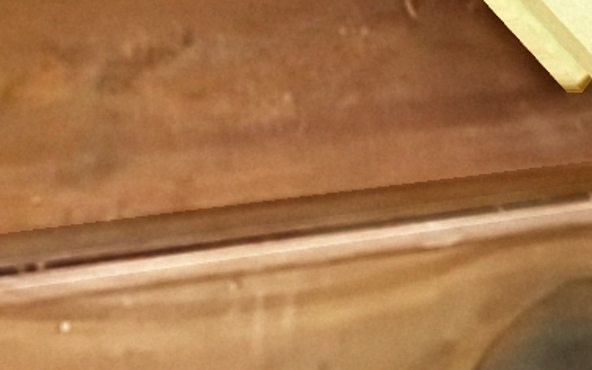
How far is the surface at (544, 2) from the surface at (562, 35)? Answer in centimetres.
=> 1.2 centimetres
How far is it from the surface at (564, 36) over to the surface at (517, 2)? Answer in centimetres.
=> 1.4 centimetres
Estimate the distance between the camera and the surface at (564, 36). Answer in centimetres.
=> 26.5 centimetres
